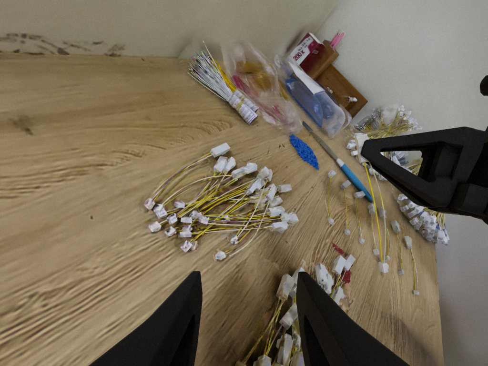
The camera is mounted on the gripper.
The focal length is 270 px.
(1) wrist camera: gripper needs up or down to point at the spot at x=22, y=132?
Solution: up
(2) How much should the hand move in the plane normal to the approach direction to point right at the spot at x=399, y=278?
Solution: right: 247 millimetres and down: 250 millimetres
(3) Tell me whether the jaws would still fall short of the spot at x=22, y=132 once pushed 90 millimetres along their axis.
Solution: yes
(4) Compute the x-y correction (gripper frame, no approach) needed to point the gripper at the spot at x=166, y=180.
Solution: left: 86 millimetres and down: 40 millimetres
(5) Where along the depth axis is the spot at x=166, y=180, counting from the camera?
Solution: 286 millimetres
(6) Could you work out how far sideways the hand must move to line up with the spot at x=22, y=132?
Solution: left: 192 millimetres
